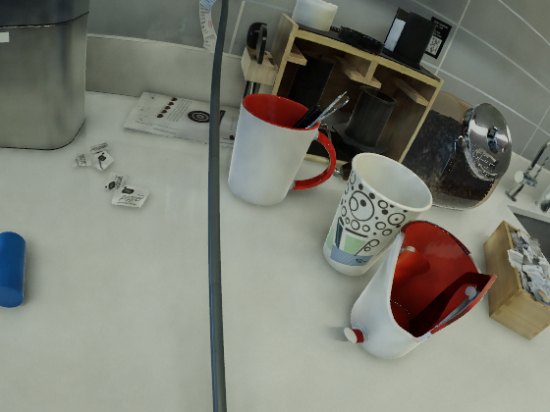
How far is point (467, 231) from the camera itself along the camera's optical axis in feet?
1.609

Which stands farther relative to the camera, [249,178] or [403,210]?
[249,178]

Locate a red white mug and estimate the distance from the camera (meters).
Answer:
(391, 337), 0.245 meters

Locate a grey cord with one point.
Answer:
(215,247)

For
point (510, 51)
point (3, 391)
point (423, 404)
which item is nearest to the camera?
point (3, 391)

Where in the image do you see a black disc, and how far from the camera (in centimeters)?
(356, 36), 38.2 centimeters

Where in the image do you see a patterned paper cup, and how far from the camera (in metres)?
[380, 221], 0.277 metres

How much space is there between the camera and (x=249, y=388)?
218 millimetres

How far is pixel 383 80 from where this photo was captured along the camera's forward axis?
531 millimetres

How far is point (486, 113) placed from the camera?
0.418 m

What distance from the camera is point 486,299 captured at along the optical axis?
369mm

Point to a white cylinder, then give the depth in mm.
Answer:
(311,18), 399 mm

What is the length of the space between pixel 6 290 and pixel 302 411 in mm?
251

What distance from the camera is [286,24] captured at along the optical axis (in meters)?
0.401

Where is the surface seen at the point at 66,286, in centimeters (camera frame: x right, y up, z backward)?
(-18.1, -7.0, -23.1)

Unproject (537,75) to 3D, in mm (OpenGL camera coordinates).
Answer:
(641, 321, -549)

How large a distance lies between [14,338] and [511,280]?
0.541 meters

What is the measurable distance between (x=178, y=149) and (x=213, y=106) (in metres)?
0.195

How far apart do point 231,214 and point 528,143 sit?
84.3cm

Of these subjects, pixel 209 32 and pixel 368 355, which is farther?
pixel 209 32

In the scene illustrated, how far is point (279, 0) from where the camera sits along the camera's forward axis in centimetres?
45.3

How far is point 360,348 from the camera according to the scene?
0.889 feet
